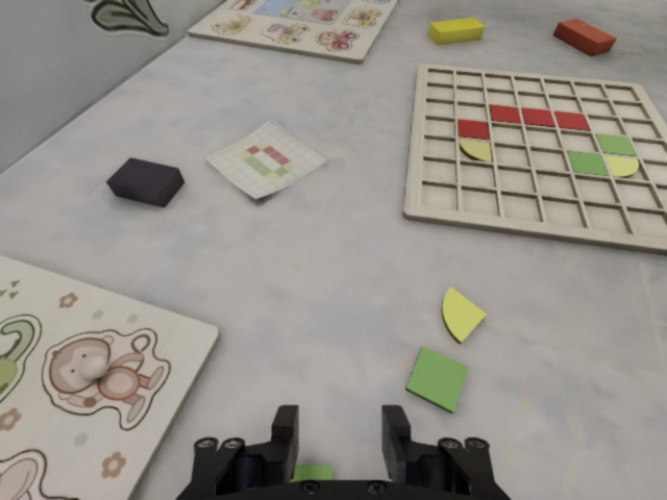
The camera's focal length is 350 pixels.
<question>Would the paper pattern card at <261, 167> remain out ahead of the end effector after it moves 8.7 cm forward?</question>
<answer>yes</answer>
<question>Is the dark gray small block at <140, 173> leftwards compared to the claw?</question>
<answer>yes</answer>
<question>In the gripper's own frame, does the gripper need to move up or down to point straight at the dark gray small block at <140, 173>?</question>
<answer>up</answer>
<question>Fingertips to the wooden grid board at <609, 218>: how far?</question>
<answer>approximately 24.6 cm</answer>
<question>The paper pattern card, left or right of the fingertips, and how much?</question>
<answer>6.2 cm left</answer>
